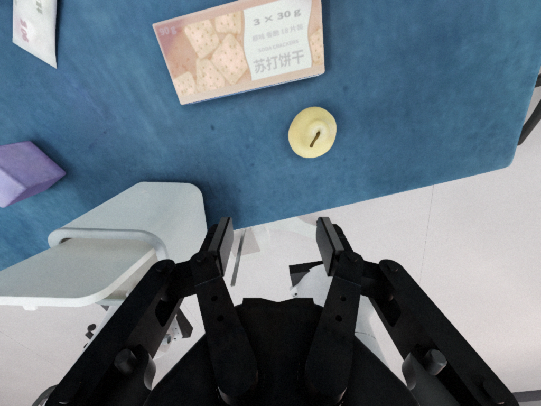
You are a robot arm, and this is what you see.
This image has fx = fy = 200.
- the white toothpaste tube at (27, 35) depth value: 0.267 metres
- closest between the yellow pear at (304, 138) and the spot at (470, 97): the yellow pear at (304, 138)
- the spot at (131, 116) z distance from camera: 0.320 metres
